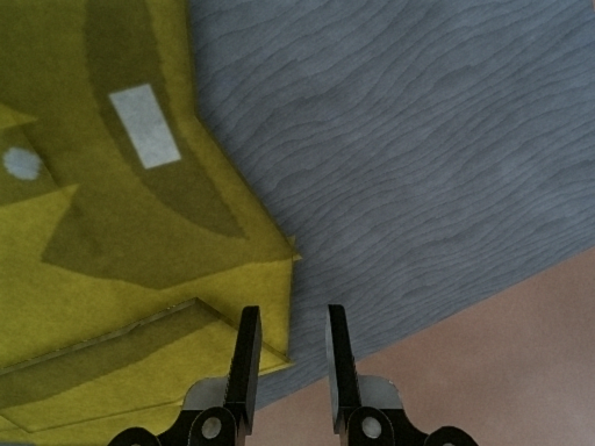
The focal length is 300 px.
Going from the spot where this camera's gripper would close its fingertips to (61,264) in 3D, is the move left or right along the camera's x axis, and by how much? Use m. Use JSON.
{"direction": "left", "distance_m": 0.085}

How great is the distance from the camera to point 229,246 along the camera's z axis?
11.8cm

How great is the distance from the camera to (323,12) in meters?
0.09

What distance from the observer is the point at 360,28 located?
0.09 metres

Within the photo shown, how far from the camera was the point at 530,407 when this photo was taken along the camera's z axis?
357 mm

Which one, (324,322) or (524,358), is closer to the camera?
(324,322)

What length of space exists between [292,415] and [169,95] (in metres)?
0.35

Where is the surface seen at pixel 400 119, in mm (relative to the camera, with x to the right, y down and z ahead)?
(36, -37, 106)

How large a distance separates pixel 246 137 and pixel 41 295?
0.10 m

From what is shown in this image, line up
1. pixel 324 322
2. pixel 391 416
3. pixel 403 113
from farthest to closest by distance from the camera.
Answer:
pixel 324 322 → pixel 403 113 → pixel 391 416

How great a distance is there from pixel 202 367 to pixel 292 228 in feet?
0.26

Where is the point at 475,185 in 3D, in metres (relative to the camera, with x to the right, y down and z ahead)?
(0.071, -0.015, 0.120)

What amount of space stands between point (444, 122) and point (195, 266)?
108 mm

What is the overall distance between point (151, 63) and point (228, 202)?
1.92 inches

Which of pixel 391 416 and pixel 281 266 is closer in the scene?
pixel 391 416

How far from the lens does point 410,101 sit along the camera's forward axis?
4.09 inches

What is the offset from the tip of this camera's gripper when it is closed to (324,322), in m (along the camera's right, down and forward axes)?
(0.015, 0.010, 0.026)

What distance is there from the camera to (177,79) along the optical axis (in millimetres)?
92

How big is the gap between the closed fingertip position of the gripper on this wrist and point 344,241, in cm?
3.9

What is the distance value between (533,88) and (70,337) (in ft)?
0.66

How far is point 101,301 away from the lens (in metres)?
0.12

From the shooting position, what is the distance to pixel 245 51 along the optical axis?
0.09 meters

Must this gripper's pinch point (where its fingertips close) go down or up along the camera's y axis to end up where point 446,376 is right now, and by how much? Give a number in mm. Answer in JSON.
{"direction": "down", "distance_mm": 125}

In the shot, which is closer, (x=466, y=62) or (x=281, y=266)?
(x=466, y=62)

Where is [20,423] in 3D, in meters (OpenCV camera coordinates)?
(-0.131, 0.095, 0.142)

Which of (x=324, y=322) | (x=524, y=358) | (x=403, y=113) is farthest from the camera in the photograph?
(x=524, y=358)

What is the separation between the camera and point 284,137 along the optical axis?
0.11 meters
